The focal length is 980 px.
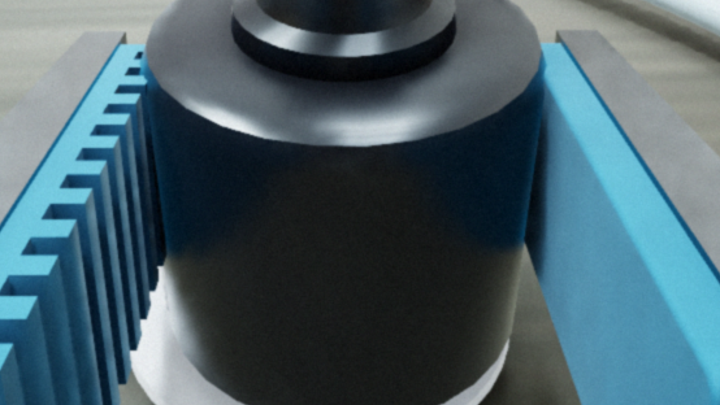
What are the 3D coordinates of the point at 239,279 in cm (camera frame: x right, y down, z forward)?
(-0.9, 0.6, 7.6)

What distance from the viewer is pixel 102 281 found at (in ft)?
0.198

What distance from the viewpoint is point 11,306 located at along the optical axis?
0.153 feet

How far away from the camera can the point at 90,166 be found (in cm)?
6.1

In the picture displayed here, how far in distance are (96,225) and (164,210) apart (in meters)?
0.021

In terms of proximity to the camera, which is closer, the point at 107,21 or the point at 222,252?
the point at 222,252

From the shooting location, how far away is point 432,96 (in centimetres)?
7.0

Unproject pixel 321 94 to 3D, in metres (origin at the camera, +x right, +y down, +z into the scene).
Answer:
(-0.003, -0.008, 0.070)

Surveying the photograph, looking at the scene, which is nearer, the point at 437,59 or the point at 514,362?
the point at 437,59

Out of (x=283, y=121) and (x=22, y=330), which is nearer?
(x=22, y=330)

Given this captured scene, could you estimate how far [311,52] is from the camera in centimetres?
7.1

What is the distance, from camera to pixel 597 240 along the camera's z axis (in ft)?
0.200

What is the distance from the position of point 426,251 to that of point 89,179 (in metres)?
0.026

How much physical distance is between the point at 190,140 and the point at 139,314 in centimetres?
1.4

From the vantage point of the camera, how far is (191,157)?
7.2cm

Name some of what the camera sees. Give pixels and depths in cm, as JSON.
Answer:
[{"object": "black lamp", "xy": [332, 235], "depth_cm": 7.1}]

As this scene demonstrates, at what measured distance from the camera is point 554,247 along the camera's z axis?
0.240 feet
